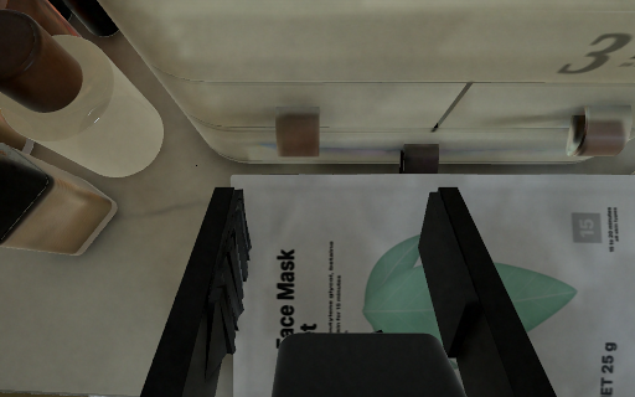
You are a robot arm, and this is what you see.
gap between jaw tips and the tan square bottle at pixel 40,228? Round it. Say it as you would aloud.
fourteen centimetres

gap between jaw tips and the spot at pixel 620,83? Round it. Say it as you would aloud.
twelve centimetres

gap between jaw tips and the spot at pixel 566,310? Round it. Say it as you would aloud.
thirteen centimetres

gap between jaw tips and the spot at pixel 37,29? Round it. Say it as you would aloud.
thirteen centimetres

